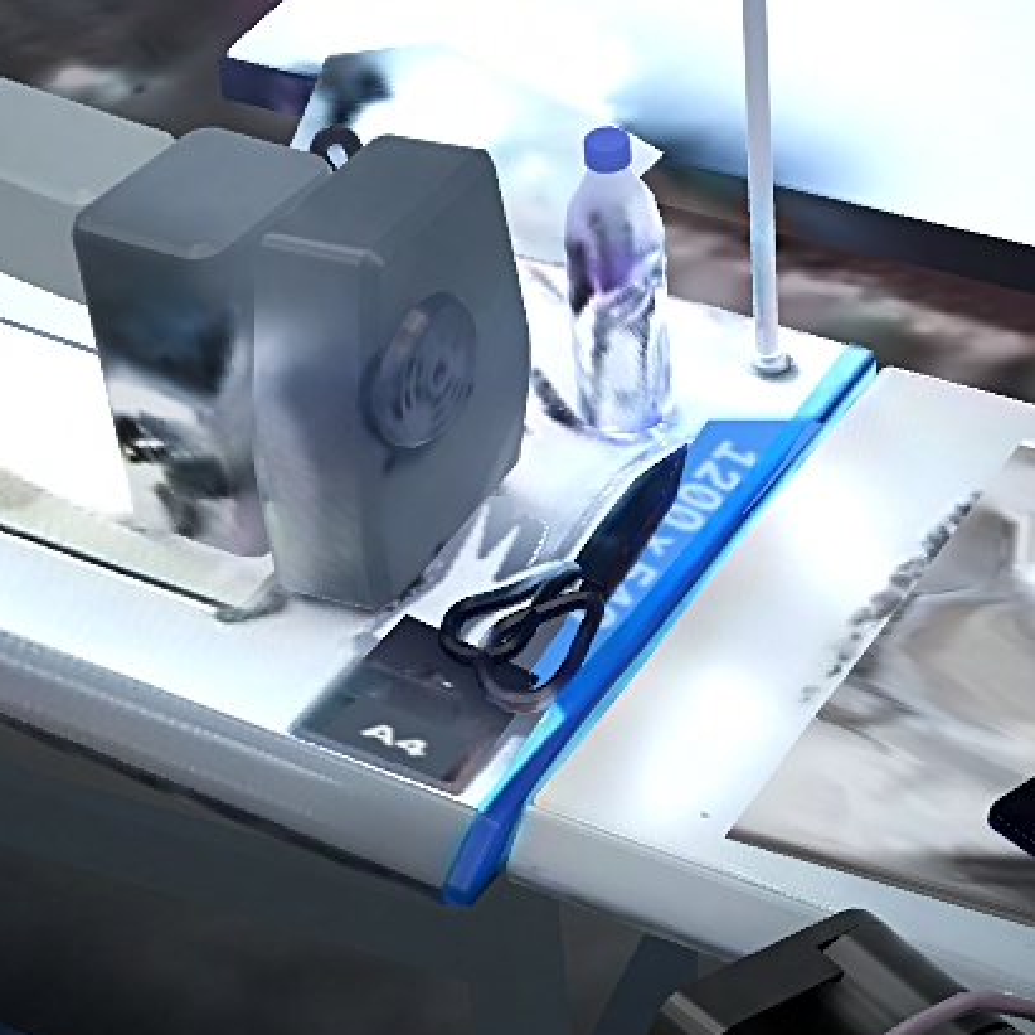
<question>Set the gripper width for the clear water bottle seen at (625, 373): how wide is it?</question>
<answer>0.07 m</answer>
